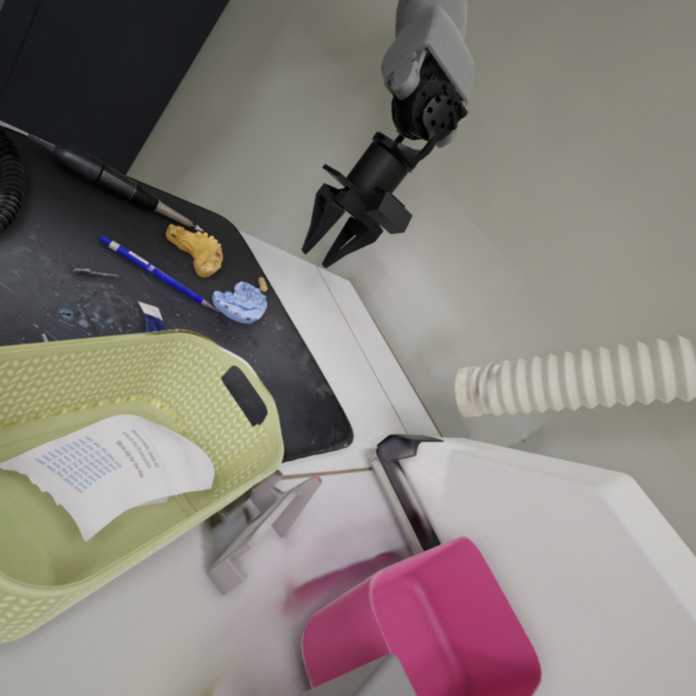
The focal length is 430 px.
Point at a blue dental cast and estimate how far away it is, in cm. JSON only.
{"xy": [243, 304], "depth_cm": 49.1}
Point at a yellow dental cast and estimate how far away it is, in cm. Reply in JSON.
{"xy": [198, 246], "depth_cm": 52.7}
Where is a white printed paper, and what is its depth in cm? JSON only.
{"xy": [99, 483], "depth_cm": 24.5}
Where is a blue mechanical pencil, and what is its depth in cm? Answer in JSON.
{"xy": [151, 268], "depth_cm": 44.0}
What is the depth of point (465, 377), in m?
0.53
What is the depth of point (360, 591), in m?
0.28
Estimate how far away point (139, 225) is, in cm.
48.5
